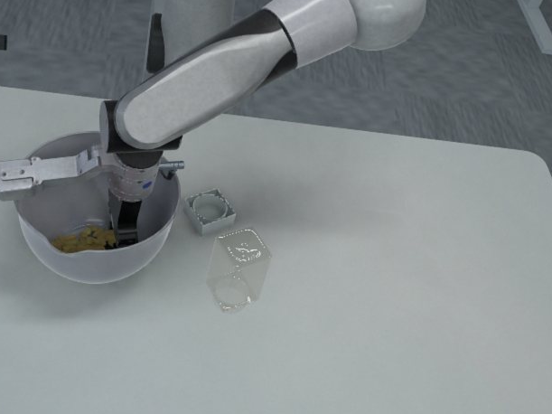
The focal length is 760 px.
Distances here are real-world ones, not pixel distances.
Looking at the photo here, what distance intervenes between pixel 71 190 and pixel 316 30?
43.1 centimetres

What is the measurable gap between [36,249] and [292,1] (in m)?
0.431

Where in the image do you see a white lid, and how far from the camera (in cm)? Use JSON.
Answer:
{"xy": [213, 213], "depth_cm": 114.8}

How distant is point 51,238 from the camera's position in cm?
104.0

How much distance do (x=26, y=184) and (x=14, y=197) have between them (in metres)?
0.023

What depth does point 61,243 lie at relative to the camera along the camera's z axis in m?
1.040

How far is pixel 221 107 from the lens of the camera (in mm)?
814

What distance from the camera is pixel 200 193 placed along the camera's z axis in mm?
1136

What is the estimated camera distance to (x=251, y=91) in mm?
833

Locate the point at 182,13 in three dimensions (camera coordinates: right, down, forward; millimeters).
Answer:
(-150, -310, 1208)

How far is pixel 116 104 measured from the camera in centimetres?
79.1

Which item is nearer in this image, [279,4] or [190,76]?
[190,76]

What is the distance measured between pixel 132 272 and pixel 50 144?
0.665ft

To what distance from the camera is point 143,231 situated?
1.068 metres

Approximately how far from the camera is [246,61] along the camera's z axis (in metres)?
0.821

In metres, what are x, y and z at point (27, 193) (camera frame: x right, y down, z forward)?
(-0.285, -0.015, 0.871)

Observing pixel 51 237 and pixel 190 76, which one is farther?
pixel 51 237
